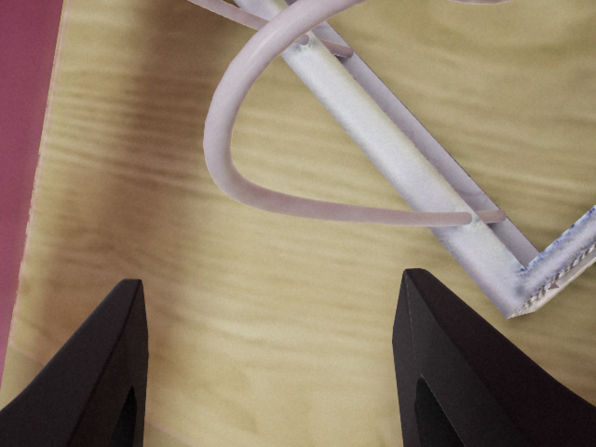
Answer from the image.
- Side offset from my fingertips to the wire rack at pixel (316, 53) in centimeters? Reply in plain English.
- Estimate: 2.5 cm to the right.
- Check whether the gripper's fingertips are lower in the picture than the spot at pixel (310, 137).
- Yes.
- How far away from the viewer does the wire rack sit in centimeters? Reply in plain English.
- It's 29.1 cm away.
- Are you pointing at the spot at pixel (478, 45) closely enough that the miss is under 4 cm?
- no
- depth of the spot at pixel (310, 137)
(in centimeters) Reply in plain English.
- Looks like 33.5 cm.
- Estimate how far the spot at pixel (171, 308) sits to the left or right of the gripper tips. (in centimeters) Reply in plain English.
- 3.8 cm to the left to line up with the spot at pixel (171, 308).
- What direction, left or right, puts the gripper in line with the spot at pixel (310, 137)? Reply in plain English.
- Right, no doubt.
